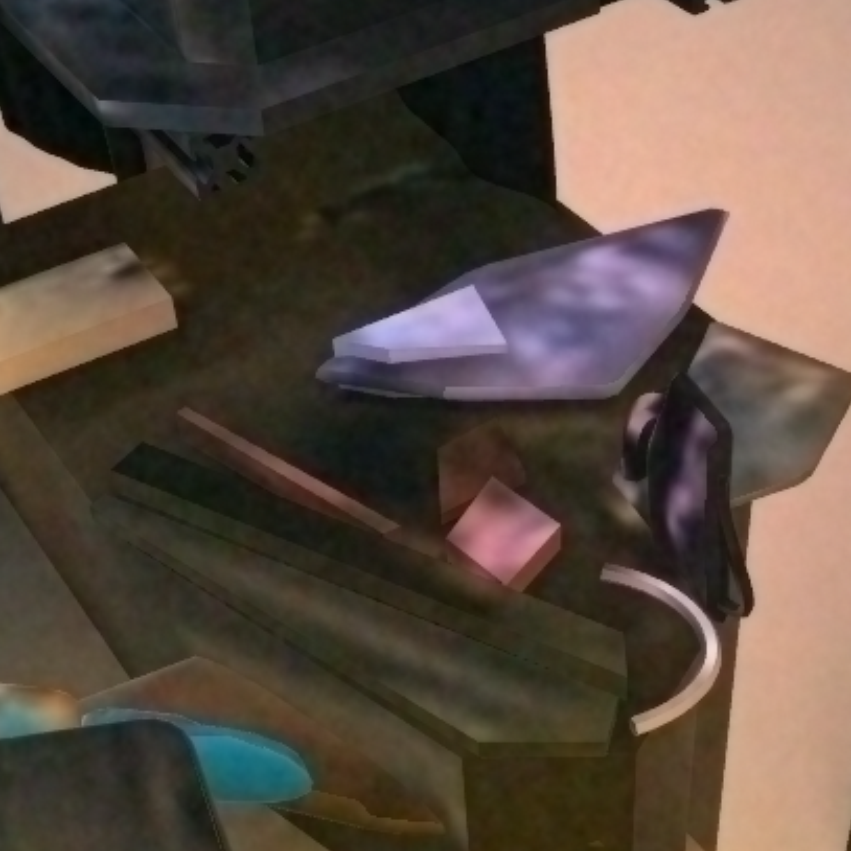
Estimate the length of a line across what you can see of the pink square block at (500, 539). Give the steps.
Real size ≈ 3.6 cm
Opposite edges: (464, 514), (541, 568)
Size in pixels = √((541 - 464)² + (568 - 514)²) = 94 px
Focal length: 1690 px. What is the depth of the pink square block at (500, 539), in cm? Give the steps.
Depth = focal length · real size / size in pixels = 1690 · 3.6 / 94 = 64.7 cm
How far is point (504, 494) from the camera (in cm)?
63.6
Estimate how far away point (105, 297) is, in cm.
73.8
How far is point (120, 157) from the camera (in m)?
1.383
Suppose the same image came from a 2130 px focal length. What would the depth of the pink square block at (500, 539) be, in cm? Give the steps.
Depth = focal length · real size / size in pixels = 2130 · 3.6 / 94 = 81.6 cm
